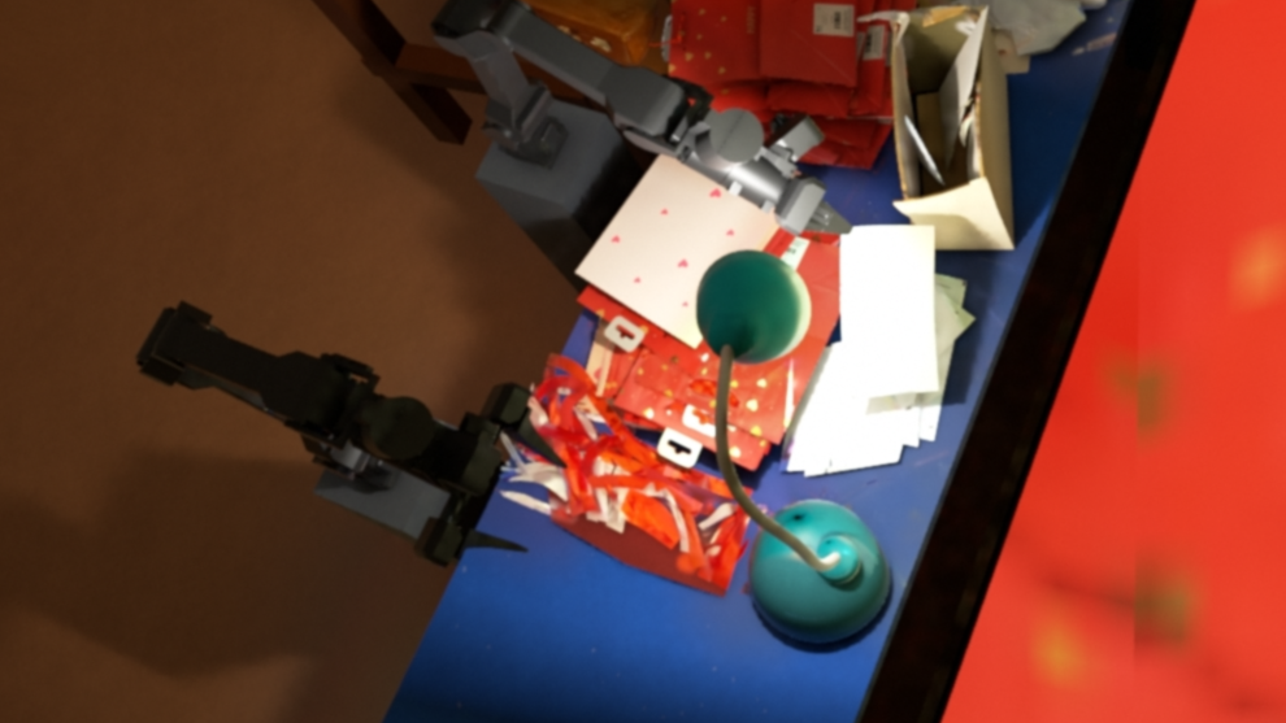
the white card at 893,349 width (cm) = 11
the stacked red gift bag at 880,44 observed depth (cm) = 192
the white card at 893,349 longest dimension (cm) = 19
